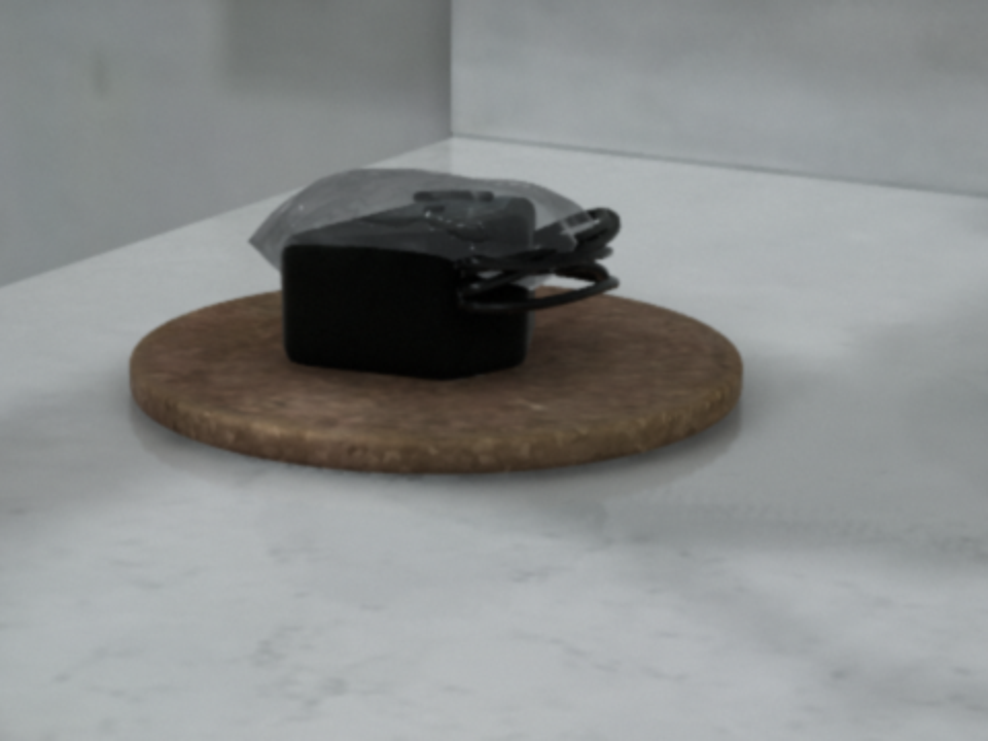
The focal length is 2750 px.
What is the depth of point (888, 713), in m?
0.597
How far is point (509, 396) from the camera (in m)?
0.789
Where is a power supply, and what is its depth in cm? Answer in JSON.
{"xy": [381, 301], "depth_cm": 79.8}
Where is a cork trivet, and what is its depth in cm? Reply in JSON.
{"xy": [630, 367], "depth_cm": 82.1}
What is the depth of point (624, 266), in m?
0.992
